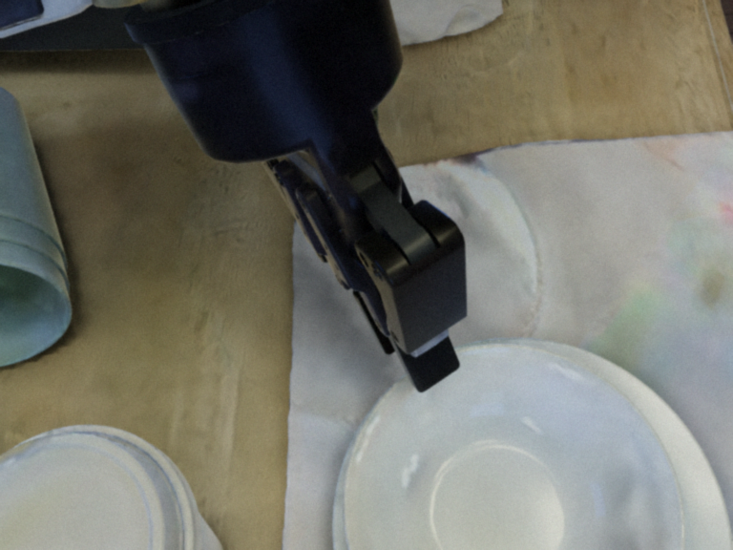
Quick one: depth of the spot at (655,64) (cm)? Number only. 45.1
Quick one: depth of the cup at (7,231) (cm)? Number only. 34.2
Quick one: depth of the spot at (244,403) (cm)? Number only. 37.2
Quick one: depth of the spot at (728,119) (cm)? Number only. 42.7
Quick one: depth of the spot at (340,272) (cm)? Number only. 25.6
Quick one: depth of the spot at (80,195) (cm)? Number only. 44.2
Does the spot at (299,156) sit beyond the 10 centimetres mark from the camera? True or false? true
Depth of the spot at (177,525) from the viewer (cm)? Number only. 23.7
